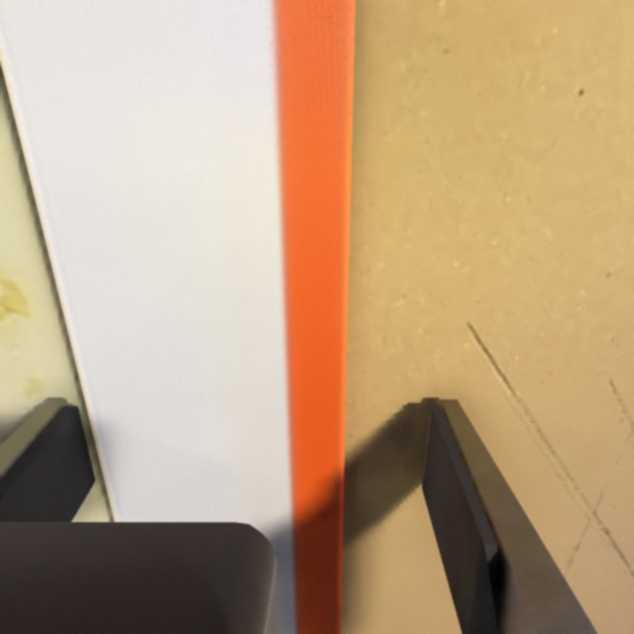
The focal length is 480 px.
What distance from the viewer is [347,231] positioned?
0.10 meters

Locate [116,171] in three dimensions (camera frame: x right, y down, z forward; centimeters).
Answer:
(-3.6, -2.6, 8.7)

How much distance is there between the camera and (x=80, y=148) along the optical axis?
85mm

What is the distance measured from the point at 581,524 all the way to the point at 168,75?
0.505 ft

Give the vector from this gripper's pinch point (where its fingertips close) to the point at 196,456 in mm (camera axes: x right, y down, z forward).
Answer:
(-14, 3, 0)

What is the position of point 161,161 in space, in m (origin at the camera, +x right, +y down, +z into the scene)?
(-0.028, -0.028, 0.087)

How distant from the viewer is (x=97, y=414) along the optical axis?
0.357ft

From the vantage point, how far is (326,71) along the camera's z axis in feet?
0.27

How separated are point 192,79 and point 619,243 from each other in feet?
0.31

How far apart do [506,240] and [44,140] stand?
3.60 inches

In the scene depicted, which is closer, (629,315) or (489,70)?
(489,70)

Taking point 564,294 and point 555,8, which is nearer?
point 555,8

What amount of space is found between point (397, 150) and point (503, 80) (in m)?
0.02

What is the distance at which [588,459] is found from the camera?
5.08 inches

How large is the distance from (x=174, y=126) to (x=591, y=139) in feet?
0.26

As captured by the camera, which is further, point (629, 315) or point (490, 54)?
point (629, 315)

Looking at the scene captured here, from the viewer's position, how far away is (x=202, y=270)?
0.10m

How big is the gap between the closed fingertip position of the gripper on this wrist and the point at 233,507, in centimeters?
2.1

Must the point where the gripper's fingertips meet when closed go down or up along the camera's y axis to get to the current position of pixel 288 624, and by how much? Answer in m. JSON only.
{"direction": "down", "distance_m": 0.061}

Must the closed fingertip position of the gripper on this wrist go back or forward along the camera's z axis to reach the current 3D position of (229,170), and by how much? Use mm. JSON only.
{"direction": "back", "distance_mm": 26}

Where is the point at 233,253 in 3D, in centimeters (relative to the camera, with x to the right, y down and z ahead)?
(-1.7, -1.3, 9.5)

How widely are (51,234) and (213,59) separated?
4.4 cm

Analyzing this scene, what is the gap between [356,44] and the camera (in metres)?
0.09

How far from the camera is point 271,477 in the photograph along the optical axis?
0.12 metres

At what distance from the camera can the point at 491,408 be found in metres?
0.12
